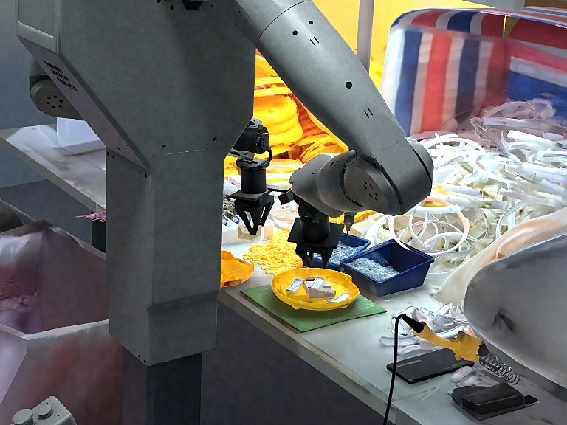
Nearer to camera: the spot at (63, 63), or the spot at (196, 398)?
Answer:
Looks like the spot at (63, 63).
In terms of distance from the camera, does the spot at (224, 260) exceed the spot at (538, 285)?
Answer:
yes
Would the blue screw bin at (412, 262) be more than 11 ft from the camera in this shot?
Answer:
no
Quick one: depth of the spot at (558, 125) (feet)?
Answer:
Its depth is about 9.0 ft.
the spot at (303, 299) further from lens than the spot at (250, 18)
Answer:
yes
